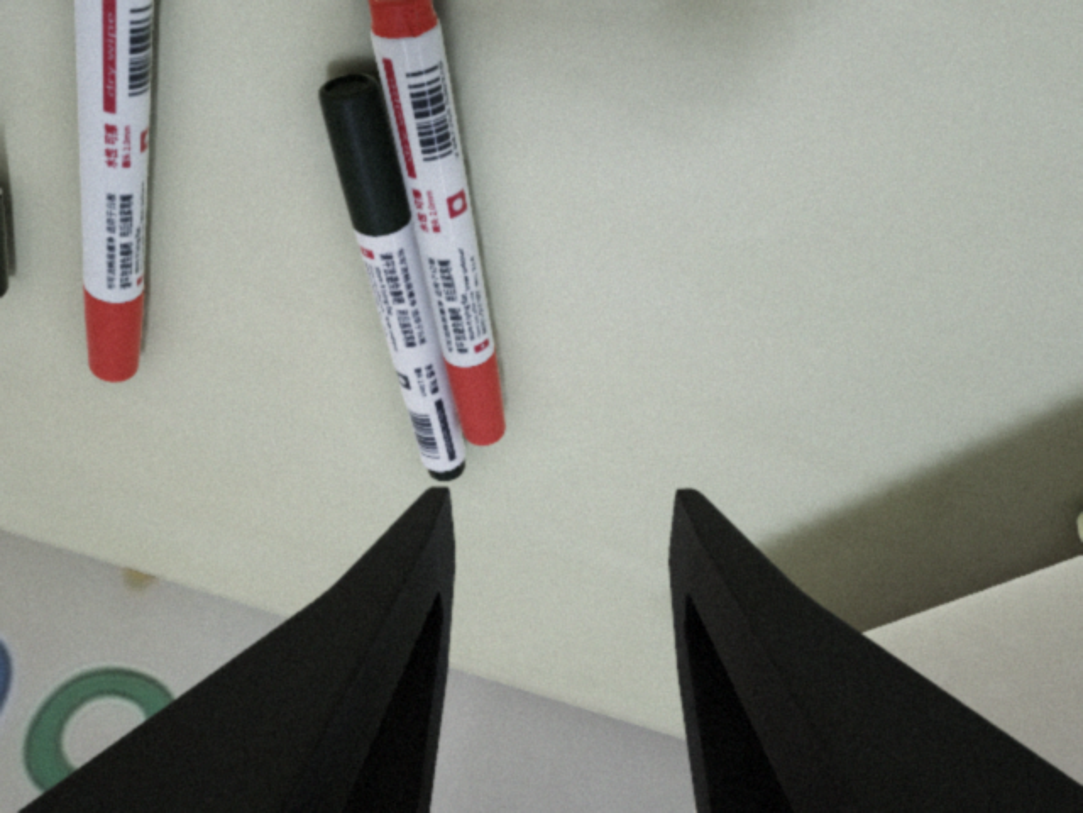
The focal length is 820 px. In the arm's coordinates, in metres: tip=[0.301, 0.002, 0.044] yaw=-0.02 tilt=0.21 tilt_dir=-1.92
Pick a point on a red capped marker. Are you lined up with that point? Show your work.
Red capped marker: pixel (109, 166)
Going straight down, the gripper lands at: (592, 122)
Error right in the picture ~ -0.119 m
Error up in the picture ~ -0.007 m
Picture right, in the arm's axes = (cos(yaw), sin(yaw)) = (cos(-0.02), sin(-0.02)) = (1.000, -0.020)
Picture up, in the arm's axes = (-sin(yaw), cos(yaw)) = (0.020, 1.000)
Move = error right * picture right + error up * picture up = -0.119 * (1.000, -0.020) + (-0.007) * (0.020, 1.000) = (-0.119, -0.005) m
Goal = tip + move = (0.301, 0.002) + (-0.119, -0.005) = (0.182, -0.003) m
Length of the move = sqrt((-0.119)**2 + (-0.005)**2) = 0.119 m
Lined up (within 0.02 m)? 0.119 >= 0.02, so no
